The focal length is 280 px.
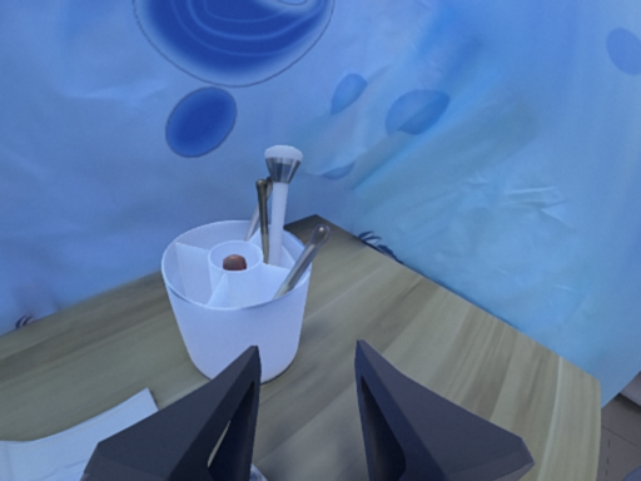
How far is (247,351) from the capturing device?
95mm

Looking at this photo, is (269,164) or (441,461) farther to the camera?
(269,164)

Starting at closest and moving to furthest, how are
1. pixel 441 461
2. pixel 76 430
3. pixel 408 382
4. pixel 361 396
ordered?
pixel 441 461 → pixel 408 382 → pixel 361 396 → pixel 76 430

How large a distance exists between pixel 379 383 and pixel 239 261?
14.9 cm

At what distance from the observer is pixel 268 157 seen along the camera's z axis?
0.774ft

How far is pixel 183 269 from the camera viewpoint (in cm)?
23.0

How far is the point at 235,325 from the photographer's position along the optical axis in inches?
6.73

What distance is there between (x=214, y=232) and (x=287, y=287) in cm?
10.5

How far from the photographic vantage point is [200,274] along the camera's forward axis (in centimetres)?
22.9

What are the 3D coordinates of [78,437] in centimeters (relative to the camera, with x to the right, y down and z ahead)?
(-19.8, 16.1, 12.2)

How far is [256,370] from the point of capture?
0.10 metres

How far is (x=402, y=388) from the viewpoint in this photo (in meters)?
0.06

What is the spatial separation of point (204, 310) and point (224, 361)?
58mm

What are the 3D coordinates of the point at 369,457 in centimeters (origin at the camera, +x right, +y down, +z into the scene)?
(1.7, 7.3, 7.3)

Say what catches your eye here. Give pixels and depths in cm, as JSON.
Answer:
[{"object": "large white handled brush", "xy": [283, 163], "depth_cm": 23.4}]

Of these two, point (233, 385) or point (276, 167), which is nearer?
point (233, 385)

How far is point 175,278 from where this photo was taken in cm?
22.3

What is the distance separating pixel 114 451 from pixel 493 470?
0.07 meters
